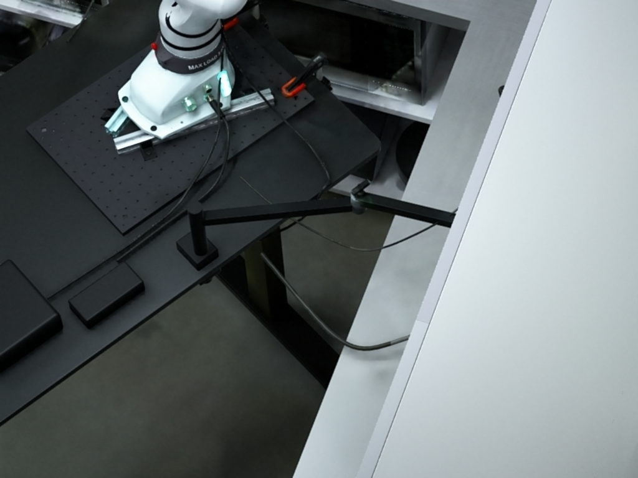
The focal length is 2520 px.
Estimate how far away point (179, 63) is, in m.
4.607
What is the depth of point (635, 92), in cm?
325.1
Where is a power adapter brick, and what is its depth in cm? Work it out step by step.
Position in the image: (108, 289)
Edges: (76, 316), (136, 273)
Span in pixels = √((136 − 76)² + (316 − 273)²) = 74 px
Actual span ≈ 13.3 cm
Depth = focal length × actual span / span in pixels = 2520 × 13.3 / 74 = 452.9 cm
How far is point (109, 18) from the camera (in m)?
4.878
